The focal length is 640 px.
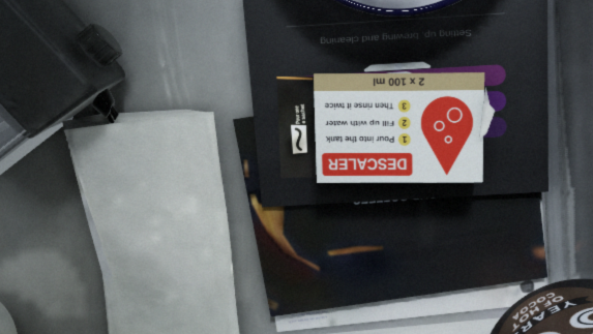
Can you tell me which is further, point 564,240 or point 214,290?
point 214,290

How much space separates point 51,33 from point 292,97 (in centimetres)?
15.4

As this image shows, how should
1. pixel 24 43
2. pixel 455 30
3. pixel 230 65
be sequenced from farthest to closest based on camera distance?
pixel 230 65
pixel 455 30
pixel 24 43

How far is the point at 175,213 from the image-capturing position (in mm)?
471

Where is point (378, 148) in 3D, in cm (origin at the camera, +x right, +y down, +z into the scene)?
(5.4, -1.2, 42.0)

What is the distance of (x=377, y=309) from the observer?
1.576ft

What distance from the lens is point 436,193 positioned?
452mm

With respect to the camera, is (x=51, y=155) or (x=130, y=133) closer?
(x=130, y=133)

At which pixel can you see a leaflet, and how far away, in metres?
(457, 244), 0.460 metres

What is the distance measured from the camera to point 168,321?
48.9 cm

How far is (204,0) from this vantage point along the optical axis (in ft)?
1.520

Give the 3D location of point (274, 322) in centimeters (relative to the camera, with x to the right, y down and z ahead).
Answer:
(-1.7, 12.1, 49.4)

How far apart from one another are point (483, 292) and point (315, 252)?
13.2 centimetres

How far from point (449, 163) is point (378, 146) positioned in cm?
4.9

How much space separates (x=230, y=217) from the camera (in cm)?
48.5

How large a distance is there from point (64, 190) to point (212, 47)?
0.155 meters

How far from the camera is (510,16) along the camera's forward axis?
43.1cm

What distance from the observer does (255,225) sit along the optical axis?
0.477 metres
